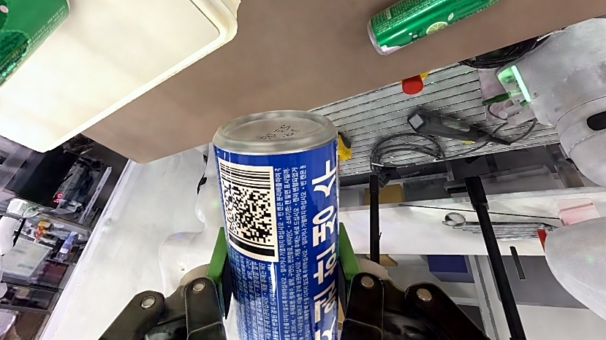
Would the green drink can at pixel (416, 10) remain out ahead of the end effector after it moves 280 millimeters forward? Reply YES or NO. NO
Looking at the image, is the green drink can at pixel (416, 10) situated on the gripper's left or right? right
